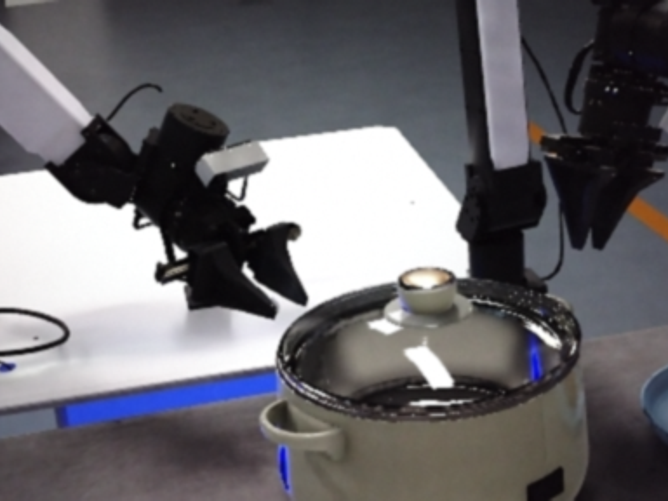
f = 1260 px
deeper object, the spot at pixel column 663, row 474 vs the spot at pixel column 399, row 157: The spot at pixel column 399, row 157.
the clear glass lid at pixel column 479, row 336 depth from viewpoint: 94.1 centimetres.
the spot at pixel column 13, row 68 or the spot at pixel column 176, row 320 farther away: The spot at pixel column 176, row 320.
